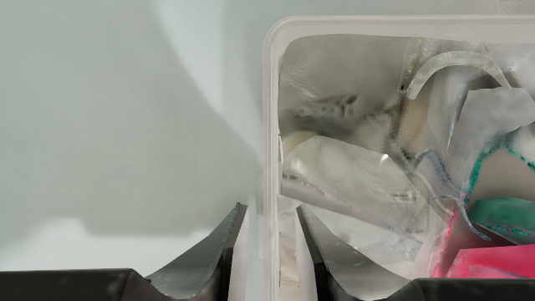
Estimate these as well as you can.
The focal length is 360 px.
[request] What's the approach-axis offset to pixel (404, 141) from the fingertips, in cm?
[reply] Around 2.5 centimeters to go.
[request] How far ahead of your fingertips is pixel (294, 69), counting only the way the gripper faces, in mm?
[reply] About 42 millimeters.
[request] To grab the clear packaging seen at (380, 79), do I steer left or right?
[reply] For the clear packaging seen at (380, 79), it's right.
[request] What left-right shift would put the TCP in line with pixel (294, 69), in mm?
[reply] It's 10 millimeters to the right.
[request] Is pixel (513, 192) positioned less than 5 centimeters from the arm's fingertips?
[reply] No.
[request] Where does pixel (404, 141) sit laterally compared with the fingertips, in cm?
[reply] Estimate: 5.8 centimeters to the right.
